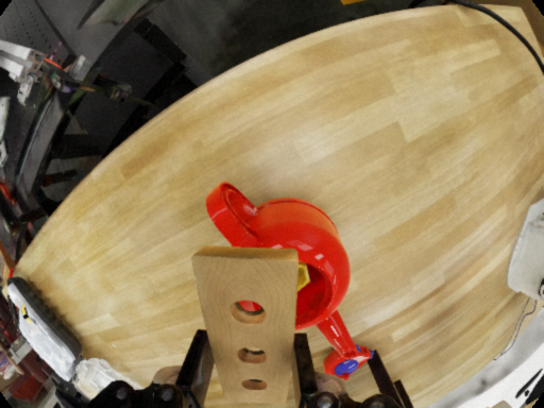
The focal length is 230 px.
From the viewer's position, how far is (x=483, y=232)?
0.236 m

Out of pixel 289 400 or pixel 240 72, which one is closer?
pixel 240 72

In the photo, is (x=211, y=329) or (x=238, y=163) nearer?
(x=211, y=329)

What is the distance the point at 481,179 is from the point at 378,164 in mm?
179

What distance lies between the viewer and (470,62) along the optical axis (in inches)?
7.12

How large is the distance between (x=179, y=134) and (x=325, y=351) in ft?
1.104

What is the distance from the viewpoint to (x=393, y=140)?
21.0cm

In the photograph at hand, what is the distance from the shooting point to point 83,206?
22.6cm

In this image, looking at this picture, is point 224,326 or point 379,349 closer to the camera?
point 224,326

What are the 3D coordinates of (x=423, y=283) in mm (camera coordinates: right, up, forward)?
(207, -108, 251)

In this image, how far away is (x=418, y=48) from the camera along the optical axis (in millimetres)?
183

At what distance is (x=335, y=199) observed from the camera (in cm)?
22.4

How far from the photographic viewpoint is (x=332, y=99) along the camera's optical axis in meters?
0.201

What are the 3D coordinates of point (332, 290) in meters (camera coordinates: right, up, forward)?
(0.044, -0.063, 0.154)

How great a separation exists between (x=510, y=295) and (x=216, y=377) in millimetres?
630

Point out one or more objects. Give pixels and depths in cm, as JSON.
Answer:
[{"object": "white insert", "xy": [56, 343], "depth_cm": 22.7}, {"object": "brown flat block", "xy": [216, 265], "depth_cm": 8.2}]

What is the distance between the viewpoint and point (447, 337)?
284 millimetres

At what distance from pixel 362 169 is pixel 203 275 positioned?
0.624 ft
